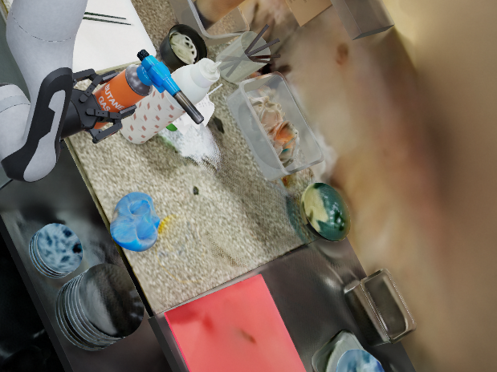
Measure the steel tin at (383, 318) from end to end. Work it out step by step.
Real span ≈ 15.1 cm
Edge pixels: (363, 279), (396, 342)
Span in the image = √((396 - 363)² + (342 - 279)²) = 71 px
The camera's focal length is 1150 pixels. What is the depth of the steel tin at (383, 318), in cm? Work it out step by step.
Distance from the camera = focal length · real span / span in the image = 1150 · 15.1 / 71 = 244.6 cm
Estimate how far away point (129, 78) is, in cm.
211.2
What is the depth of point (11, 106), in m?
1.94
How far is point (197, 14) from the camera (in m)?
2.52
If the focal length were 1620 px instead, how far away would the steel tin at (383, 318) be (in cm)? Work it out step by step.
Distance from the camera = focal length · real span / span in the image = 1620 · 15.1 / 71 = 344.5 cm
